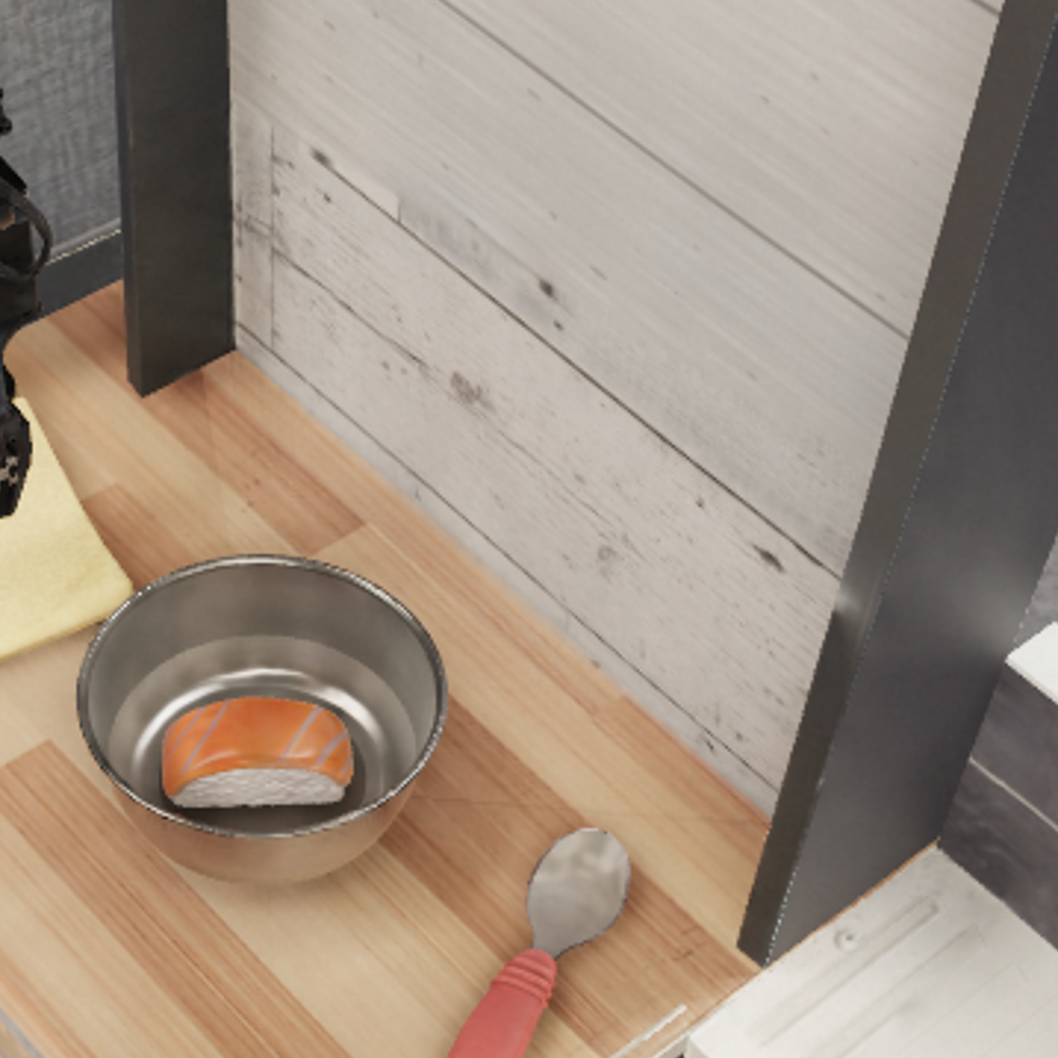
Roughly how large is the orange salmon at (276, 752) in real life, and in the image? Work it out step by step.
Physical size ≈ 6.1 cm
Opposite edges: (162, 752), (350, 752)
Size in the image = 350 − 162 = 188 px
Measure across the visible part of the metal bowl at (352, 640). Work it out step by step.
Physical size ≈ 11.5 cm
Opposite edges: (100, 625), (409, 798)
Size in the image = √((409 − 100)² + (798 − 625)²) = 354 px
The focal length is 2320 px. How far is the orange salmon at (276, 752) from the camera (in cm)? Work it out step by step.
Depth = focal length × physical size ÷ size in the image = 2320 × 6.1 ÷ 188 = 75.3 cm
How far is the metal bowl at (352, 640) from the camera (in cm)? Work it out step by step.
Depth = focal length × physical size ÷ size in the image = 2320 × 11.5 ÷ 354 = 75.4 cm
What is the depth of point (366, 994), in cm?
72.2
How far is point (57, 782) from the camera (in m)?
0.761
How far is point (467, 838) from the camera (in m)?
0.760
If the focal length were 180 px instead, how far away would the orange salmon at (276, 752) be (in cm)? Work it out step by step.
Depth = focal length × physical size ÷ size in the image = 180 × 6.1 ÷ 188 = 5.8 cm
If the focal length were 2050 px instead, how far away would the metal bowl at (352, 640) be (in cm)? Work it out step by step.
Depth = focal length × physical size ÷ size in the image = 2050 × 11.5 ÷ 354 = 66.6 cm
